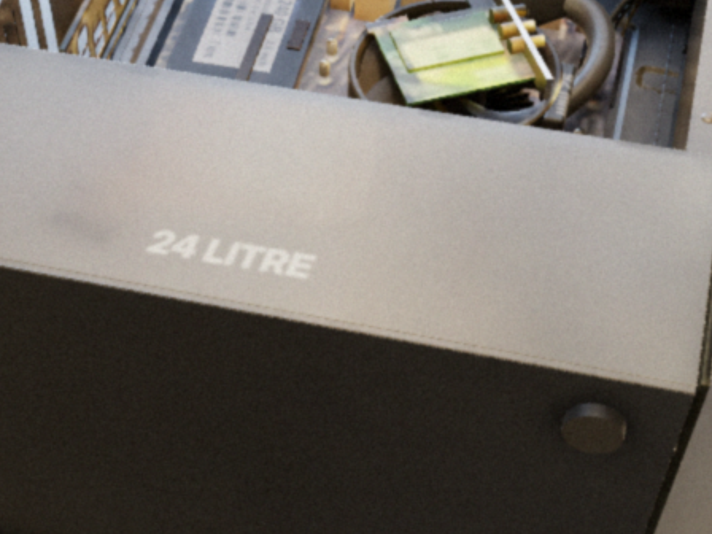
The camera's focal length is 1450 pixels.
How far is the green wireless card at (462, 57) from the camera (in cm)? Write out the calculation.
True span ≈ 7.7 cm
Edge pixels: (397, 87), (535, 26)
Span in pixels = √((535 − 397)² + (87 − 26)²) = 151 px
Distance from the camera = focal length × true span ÷ span in pixels = 1450 × 7.7 ÷ 151 = 73.9 cm
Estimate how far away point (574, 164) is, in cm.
50.0
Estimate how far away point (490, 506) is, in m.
0.523
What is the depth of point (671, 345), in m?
0.455
